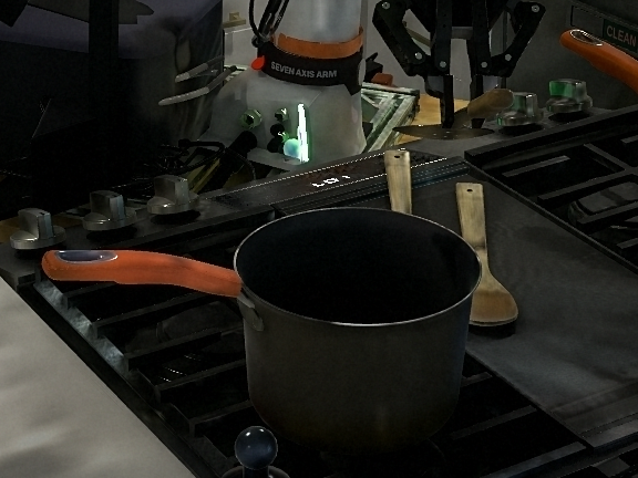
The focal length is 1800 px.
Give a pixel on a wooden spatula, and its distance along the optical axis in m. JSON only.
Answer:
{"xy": [397, 178], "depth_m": 1.820}

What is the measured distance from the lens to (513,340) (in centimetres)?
156.2

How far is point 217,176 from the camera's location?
225.4 centimetres

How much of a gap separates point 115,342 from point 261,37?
0.31m

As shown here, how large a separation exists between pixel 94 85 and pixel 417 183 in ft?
1.56

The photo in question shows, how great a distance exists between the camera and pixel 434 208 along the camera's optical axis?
1.79 metres

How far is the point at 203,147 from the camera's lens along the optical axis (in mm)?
2309

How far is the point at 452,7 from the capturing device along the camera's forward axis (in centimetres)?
139.0

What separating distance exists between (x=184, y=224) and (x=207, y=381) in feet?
1.07

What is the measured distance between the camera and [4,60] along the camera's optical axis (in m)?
2.18

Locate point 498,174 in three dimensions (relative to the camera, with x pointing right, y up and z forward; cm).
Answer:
(19.1, 6.9, 191.3)

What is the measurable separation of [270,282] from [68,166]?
714 mm

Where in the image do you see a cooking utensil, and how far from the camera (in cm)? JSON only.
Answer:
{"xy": [497, 99], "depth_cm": 121.3}

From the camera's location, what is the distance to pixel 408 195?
1.79 m

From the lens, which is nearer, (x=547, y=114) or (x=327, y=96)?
(x=547, y=114)

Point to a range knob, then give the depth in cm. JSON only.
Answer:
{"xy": [177, 193], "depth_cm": 178.8}

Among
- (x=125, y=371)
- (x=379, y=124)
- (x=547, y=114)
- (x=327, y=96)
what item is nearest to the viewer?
(x=125, y=371)

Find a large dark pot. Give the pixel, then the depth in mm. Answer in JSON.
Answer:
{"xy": [352, 299], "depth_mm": 1511}

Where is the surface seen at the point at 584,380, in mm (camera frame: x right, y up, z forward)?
(222, -118, 1506)

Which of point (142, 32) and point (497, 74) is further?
point (142, 32)

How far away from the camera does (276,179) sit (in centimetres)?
192.8
